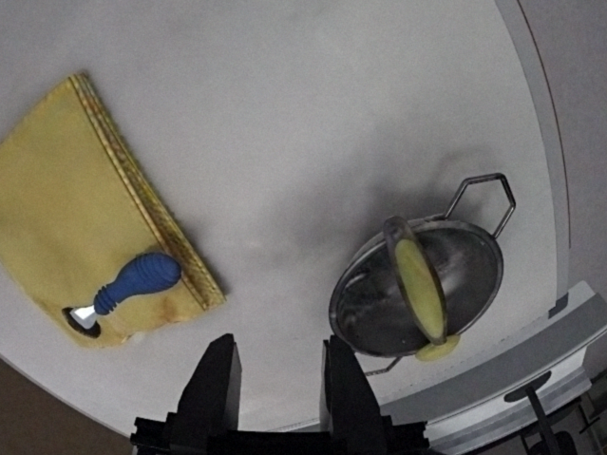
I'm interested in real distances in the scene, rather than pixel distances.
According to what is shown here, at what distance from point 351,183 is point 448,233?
62mm

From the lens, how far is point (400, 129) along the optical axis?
0.13 metres

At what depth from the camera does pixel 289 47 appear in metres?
0.11

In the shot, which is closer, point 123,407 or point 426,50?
point 426,50

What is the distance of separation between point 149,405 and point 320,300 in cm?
25.1

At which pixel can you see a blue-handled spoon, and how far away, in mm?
(162, 269), 132 mm

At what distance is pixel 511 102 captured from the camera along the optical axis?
0.12m

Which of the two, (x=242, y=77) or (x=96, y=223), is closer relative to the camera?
(x=242, y=77)

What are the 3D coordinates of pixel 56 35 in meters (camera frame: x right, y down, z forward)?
(-0.115, -0.092, 0.094)

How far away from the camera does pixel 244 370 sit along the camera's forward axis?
0.23 meters

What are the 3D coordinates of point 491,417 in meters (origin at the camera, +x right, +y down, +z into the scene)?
(0.287, 0.283, 0.348)

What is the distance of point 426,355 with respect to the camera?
0.17m

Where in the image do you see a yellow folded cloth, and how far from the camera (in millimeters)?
(35, 222), 135 millimeters

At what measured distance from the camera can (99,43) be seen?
0.330ft

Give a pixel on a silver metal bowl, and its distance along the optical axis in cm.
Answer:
[470, 255], 16.2 cm

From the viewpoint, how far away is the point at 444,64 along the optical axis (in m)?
0.12

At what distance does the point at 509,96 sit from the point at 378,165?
0.08 meters

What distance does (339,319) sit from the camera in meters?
0.16

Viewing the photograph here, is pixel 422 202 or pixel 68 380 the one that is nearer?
pixel 422 202

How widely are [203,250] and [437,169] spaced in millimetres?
129
